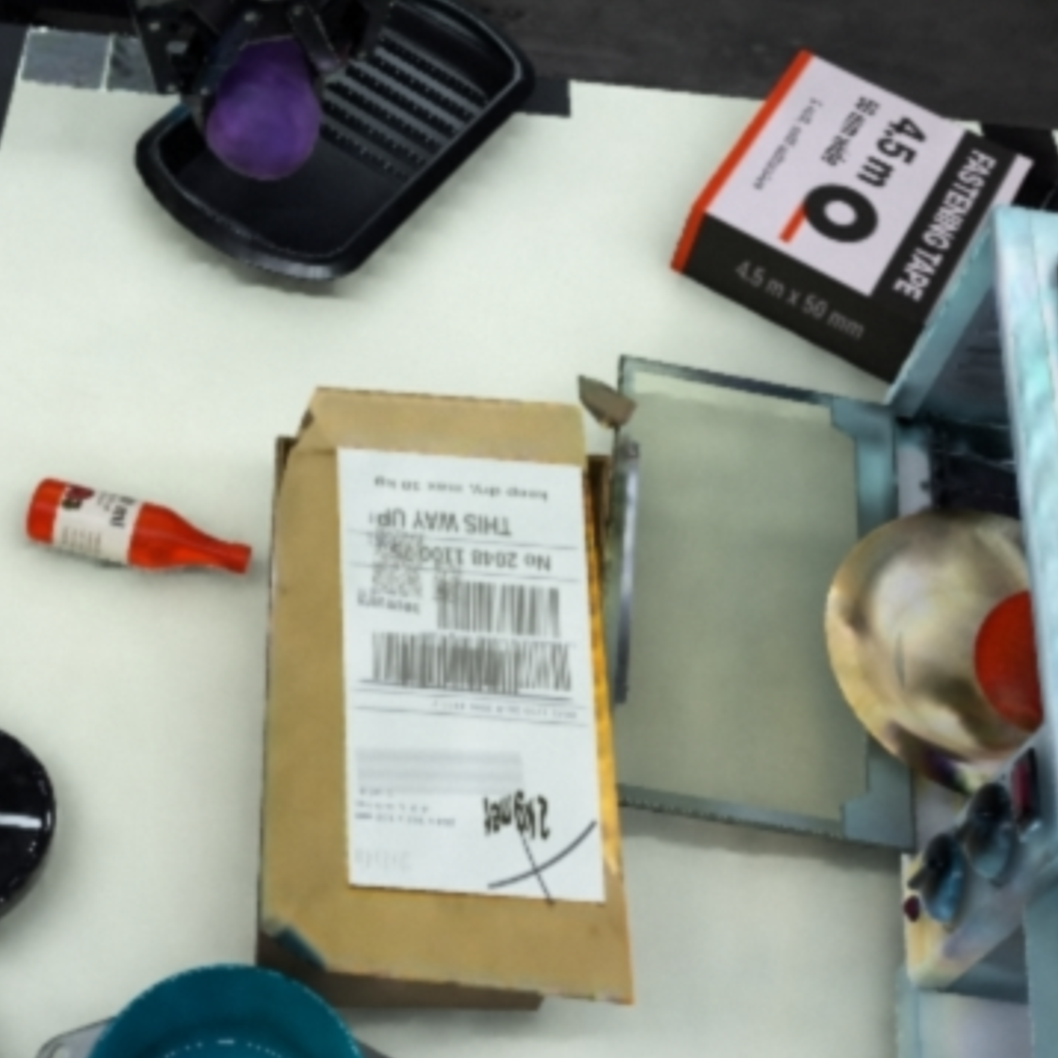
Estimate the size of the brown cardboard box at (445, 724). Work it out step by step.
True size ≈ 26.9 cm
Opposite edges: (444, 1007), (447, 396)
Size in pixels = sqrt((447 - 444)^2 + (1007 - 396)^2) = 611 px
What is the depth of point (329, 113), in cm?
106.2
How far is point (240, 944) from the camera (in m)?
0.771
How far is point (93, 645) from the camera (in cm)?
84.5
